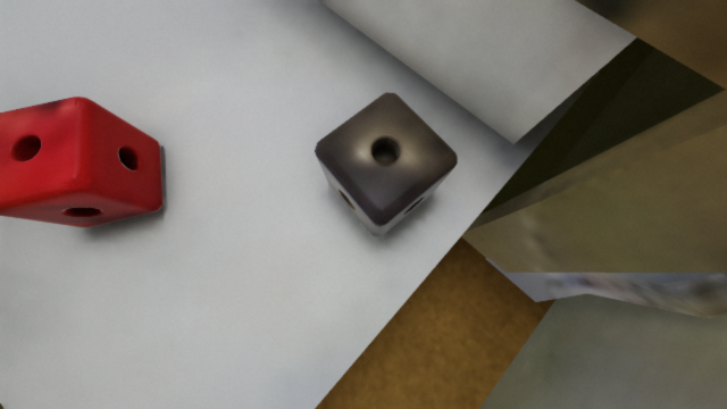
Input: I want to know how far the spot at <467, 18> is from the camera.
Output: 0.091 m.
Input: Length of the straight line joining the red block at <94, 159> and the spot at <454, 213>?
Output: ~0.132 m
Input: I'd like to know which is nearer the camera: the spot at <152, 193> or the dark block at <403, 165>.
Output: That would be the dark block at <403, 165>.
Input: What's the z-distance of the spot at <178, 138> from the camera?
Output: Looks like 0.121 m.
